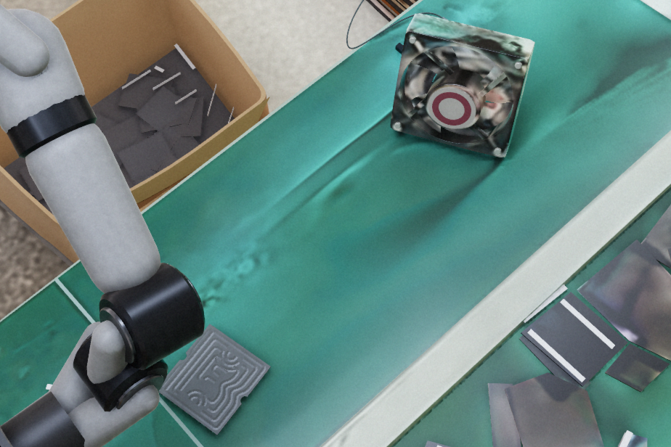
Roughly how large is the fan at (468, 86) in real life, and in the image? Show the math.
True span ≈ 12.6 cm
Edge pixels: (398, 69), (521, 99)
Apparent span = √((521 - 398)² + (99 - 69)²) = 127 px
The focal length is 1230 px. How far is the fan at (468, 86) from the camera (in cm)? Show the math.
Distance from the camera = focal length · true span / apparent span = 1230 · 12.6 / 127 = 122.0 cm
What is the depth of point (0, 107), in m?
0.898
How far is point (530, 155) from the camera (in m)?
1.271
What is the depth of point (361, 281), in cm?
119.8
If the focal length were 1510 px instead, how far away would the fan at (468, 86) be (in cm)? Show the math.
Distance from the camera = focal length · true span / apparent span = 1510 · 12.6 / 127 = 149.8 cm
